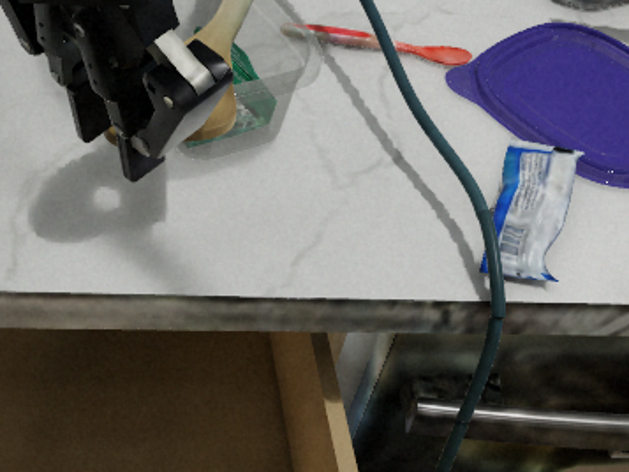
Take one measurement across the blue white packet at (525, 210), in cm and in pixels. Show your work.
Real size ≈ 4.5 cm
Endpoints: (496, 204), (565, 218)
Size in pixels = sqrt((565 - 496)^2 + (218 - 204)^2) = 70 px
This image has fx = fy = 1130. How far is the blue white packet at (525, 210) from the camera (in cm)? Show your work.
Distance = focal length * real size / size in pixels = 1130 * 4.5 / 70 = 72.6 cm
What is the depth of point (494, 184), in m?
0.756
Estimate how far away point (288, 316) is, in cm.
65.8
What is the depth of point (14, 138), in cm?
69.5
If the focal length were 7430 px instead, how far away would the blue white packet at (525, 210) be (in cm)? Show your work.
Distance = focal length * real size / size in pixels = 7430 * 4.5 / 70 = 477.6 cm
